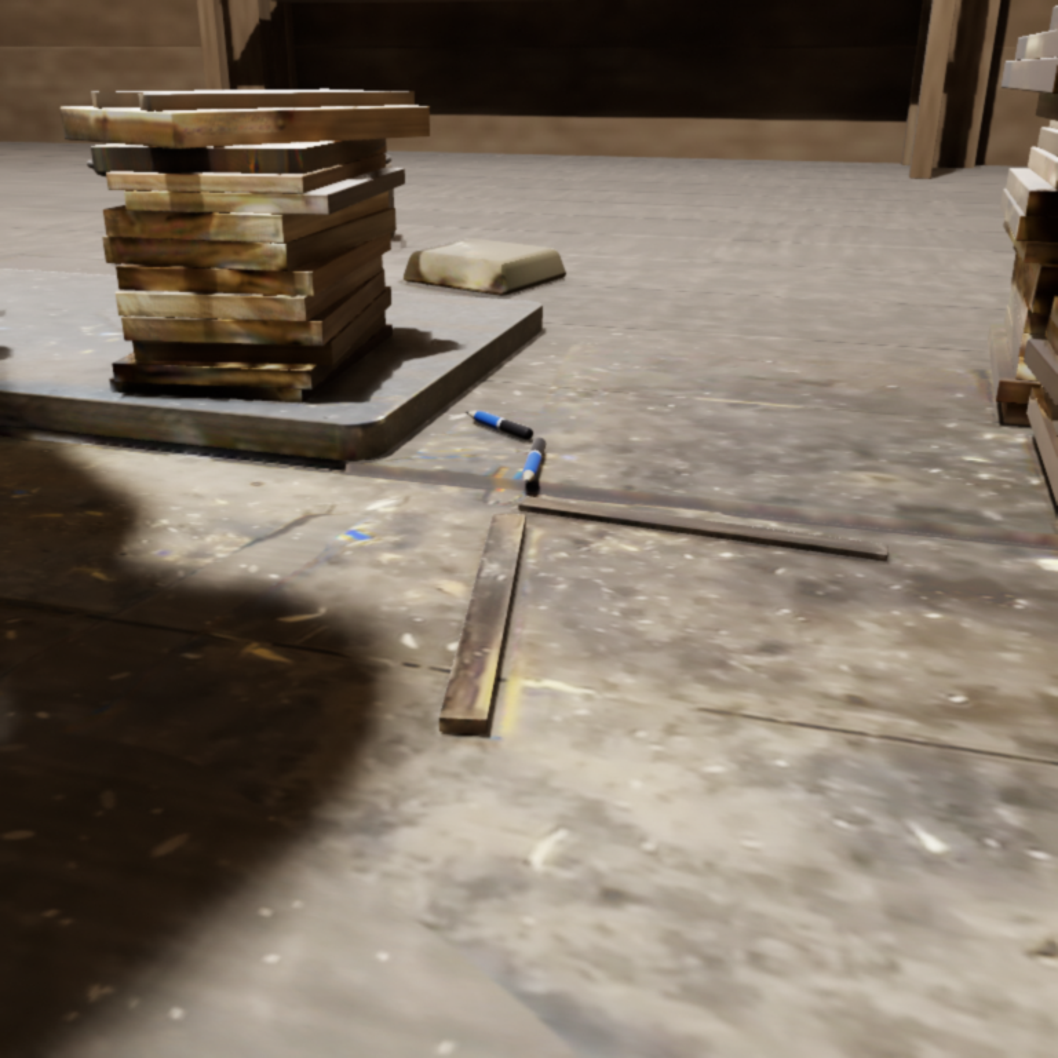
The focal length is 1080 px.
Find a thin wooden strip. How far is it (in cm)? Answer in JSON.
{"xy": [471, 670], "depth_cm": 37.3}
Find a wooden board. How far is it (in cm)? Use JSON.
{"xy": [323, 156], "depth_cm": 58.7}
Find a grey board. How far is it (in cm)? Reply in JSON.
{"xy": [389, 400], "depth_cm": 60.7}
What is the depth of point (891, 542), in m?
0.493
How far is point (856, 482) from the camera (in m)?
0.550
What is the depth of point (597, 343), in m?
0.828
